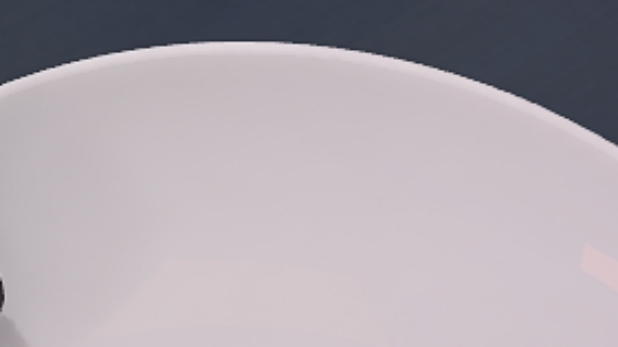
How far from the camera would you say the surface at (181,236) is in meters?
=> 0.840
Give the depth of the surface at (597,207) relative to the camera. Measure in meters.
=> 0.843
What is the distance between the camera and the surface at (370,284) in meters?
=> 0.847
